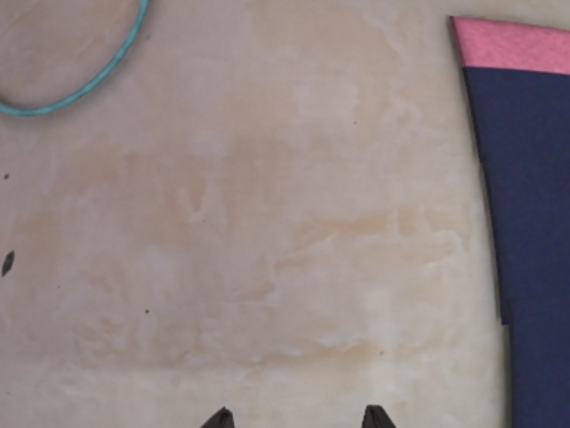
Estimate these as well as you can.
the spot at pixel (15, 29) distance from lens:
17.8 cm
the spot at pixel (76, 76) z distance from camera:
17.3 cm
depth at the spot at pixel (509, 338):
14.8 cm
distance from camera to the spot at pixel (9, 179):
16.8 cm
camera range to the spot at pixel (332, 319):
15.7 cm
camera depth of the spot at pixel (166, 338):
15.8 cm
